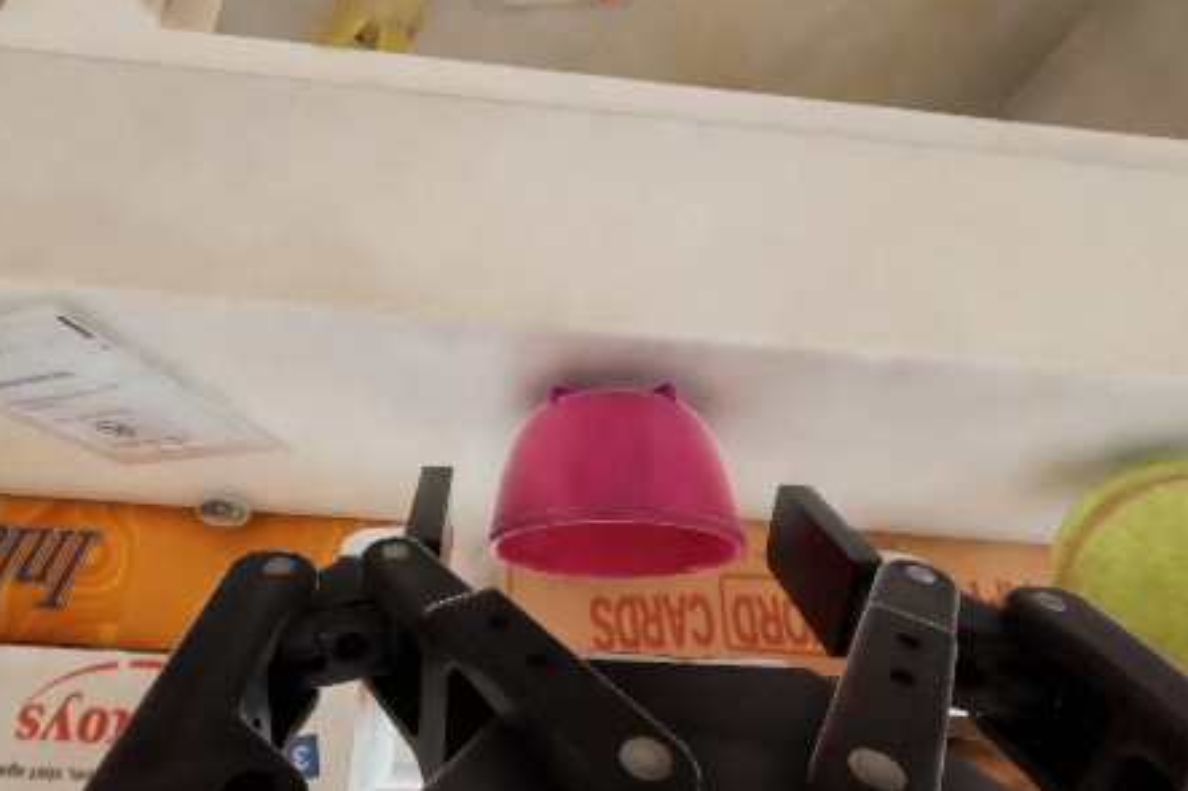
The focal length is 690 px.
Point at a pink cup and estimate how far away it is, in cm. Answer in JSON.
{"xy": [588, 513], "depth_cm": 13.5}
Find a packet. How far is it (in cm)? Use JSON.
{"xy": [100, 384], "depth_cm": 15.9}
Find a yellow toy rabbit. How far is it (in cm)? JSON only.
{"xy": [363, 1], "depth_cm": 39.7}
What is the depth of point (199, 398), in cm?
16.9
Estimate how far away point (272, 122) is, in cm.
15.3
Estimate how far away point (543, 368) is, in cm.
15.4
